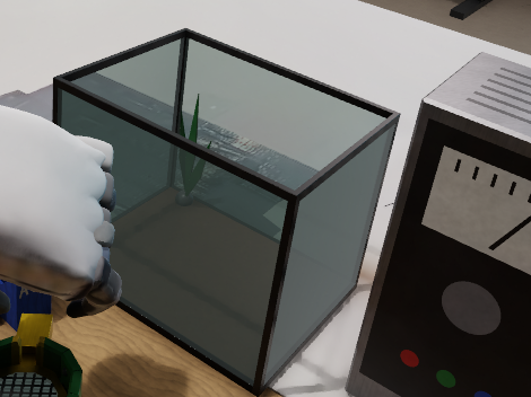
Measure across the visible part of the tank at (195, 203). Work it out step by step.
Actual size ≈ 21.5 cm
Endpoints: (147, 325), (255, 55)
Size in pixels = sqrt((255 - 147)^2 + (325 - 55)^2) = 291 px
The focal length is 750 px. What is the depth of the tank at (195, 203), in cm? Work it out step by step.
Depth = focal length * actual size / size in pixels = 750 * 21.5 / 291 = 55.4 cm
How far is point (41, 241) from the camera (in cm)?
33.7
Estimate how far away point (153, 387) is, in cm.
48.3
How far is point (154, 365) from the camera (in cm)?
49.9
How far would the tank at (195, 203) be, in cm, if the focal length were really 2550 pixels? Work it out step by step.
Depth = focal length * actual size / size in pixels = 2550 * 21.5 / 291 = 188.4 cm
